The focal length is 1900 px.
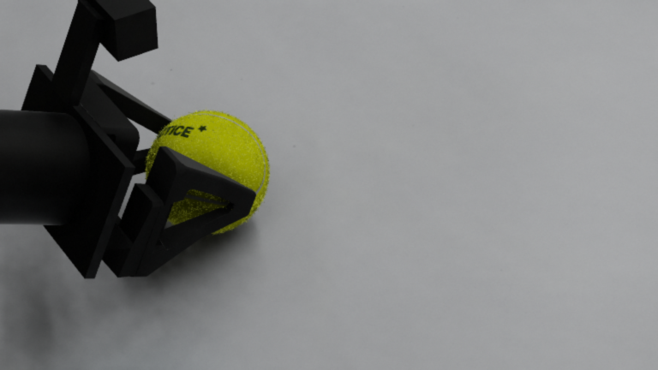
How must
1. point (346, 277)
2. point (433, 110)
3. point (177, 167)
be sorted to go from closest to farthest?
1. point (177, 167)
2. point (346, 277)
3. point (433, 110)

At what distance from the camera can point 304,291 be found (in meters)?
1.002

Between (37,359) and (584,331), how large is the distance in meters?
0.284

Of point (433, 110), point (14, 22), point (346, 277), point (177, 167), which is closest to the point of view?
point (177, 167)

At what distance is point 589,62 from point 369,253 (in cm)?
18.9

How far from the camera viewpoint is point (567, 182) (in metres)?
1.034

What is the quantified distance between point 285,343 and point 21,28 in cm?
33.3

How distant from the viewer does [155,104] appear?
3.701 feet

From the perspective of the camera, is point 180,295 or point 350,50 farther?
point 350,50

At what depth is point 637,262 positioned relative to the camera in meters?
0.985

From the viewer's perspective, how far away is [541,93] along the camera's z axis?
3.572 feet

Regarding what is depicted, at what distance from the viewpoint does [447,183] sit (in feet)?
3.432

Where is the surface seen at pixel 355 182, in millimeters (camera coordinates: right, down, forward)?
(15, -1, 1057)

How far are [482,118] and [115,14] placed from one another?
10.25 inches

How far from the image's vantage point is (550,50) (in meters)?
1.115

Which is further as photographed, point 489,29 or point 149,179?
point 489,29

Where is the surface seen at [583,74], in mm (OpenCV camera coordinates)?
(147, -63, 1095)

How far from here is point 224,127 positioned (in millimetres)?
1001

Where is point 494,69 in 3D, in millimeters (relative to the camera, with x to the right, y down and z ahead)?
(97, -67, 1109)

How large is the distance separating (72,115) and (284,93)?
19.5 centimetres

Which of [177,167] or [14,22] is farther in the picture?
[14,22]

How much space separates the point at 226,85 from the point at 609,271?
10.84 inches

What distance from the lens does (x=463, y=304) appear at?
980mm
